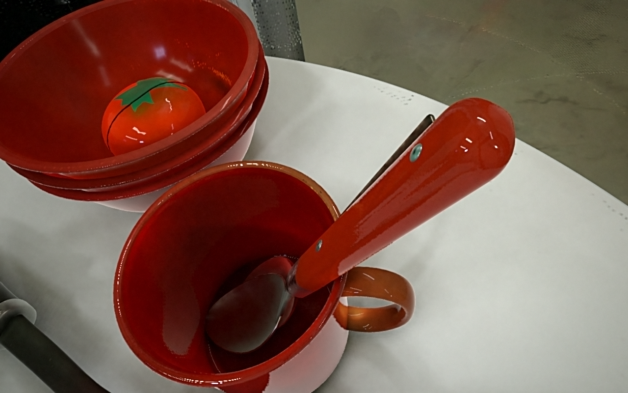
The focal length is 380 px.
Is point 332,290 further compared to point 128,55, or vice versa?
point 128,55

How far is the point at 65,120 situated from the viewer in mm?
257

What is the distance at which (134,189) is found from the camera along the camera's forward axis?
19.9cm

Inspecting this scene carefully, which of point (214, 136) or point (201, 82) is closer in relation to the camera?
point (214, 136)

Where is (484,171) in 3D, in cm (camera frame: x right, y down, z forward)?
(3.0, -0.4, 6.8)

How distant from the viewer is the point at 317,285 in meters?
0.128

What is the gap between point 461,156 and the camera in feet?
0.220

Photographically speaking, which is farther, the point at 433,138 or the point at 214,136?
the point at 214,136

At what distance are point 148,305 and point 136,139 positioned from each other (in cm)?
9.6

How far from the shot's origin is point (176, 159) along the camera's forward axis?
193 mm

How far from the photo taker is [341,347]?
0.180 metres

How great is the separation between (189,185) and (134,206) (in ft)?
0.260

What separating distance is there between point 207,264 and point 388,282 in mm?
101

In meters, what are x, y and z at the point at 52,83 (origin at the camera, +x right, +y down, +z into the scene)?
(-0.175, -0.076, 0.257)

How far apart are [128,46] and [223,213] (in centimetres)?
17.7

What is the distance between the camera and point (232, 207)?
186 millimetres

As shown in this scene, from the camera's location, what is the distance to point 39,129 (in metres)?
0.238
